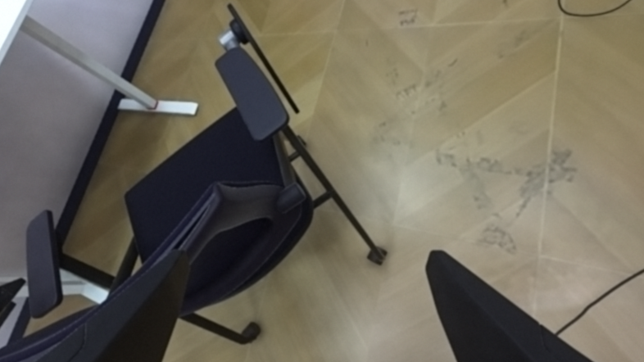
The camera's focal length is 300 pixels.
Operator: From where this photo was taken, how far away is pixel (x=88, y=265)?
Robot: I'd say 63 centimeters.
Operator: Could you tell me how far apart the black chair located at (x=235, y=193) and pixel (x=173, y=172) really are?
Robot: Roughly 51 centimeters in a straight line.
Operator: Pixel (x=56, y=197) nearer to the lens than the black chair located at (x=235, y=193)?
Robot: no
